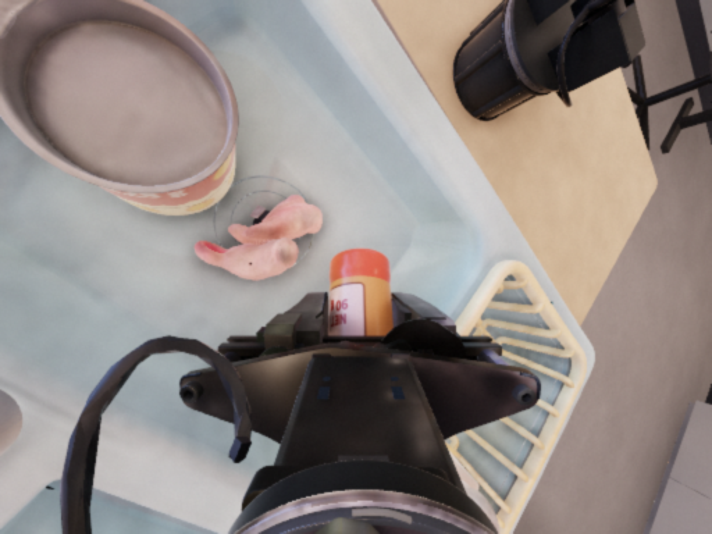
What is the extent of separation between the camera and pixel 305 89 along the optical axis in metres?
0.159

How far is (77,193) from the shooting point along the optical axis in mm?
121

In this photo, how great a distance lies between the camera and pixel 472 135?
0.297 m

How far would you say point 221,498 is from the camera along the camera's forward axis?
0.102m

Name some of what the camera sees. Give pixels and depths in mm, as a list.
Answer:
- yellow dish rack (473, 309): 145 mm
- pink toy (274, 235): 141 mm

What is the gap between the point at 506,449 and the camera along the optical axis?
192mm

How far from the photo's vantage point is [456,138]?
14.3 cm

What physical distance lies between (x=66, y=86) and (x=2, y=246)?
7.6 cm

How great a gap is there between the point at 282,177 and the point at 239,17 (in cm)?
8.8

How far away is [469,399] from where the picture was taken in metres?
0.072

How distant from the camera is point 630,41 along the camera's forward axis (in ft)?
0.650

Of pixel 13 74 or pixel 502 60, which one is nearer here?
pixel 13 74

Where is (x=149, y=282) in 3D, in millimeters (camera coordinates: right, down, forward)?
(-110, 9, 134)

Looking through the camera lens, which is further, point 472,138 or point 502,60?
point 472,138

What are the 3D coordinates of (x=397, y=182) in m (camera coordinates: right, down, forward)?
(0.028, -0.058, 0.174)

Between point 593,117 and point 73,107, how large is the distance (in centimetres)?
59.3

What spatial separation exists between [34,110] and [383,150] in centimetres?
14.4

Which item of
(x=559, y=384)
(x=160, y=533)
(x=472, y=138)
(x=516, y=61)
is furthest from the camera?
(x=472, y=138)
